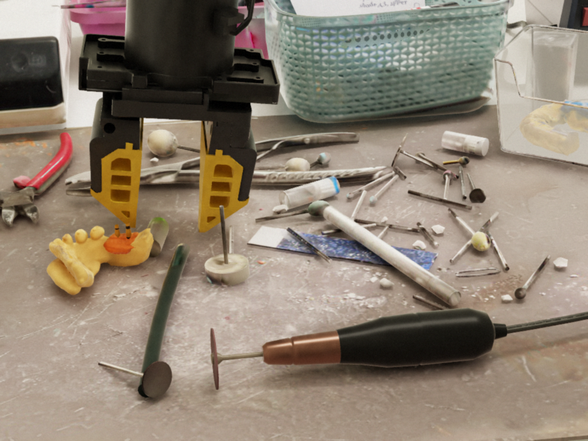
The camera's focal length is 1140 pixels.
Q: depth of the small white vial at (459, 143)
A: 74.0 centimetres
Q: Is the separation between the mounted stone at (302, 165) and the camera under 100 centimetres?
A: yes
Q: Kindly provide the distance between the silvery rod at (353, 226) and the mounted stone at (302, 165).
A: 9.3 centimetres
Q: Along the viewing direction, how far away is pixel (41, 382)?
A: 51.9 centimetres
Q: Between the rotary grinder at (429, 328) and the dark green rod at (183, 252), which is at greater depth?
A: the dark green rod
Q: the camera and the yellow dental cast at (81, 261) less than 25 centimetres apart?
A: no
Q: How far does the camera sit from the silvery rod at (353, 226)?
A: 63.0 centimetres
